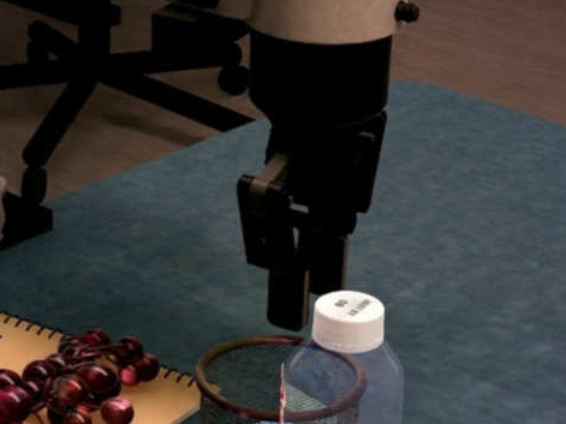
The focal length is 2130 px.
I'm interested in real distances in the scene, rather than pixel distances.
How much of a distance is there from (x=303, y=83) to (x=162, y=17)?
0.273ft

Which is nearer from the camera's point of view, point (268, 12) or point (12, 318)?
point (268, 12)

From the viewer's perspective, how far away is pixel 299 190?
1.13m

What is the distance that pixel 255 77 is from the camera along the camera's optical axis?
1117 millimetres

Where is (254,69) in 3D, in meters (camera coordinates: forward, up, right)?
(1.117, 0.075, -0.015)

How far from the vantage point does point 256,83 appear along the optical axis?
43.97 inches

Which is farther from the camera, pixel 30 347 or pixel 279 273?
pixel 30 347

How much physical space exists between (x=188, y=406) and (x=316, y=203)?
15.7 cm

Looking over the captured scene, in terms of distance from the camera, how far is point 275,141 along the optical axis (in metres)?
1.11

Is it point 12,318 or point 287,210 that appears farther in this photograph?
point 12,318

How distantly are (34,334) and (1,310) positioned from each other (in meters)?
0.03

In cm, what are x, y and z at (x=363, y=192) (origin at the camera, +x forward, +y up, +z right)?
(119.8, 1.1, 4.5)

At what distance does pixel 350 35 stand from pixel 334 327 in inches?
7.68

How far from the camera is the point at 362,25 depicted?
42.52 inches

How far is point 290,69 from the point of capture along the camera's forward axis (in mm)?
1096

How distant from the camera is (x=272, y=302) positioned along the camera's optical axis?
3.802 feet

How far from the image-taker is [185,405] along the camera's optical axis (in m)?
1.21
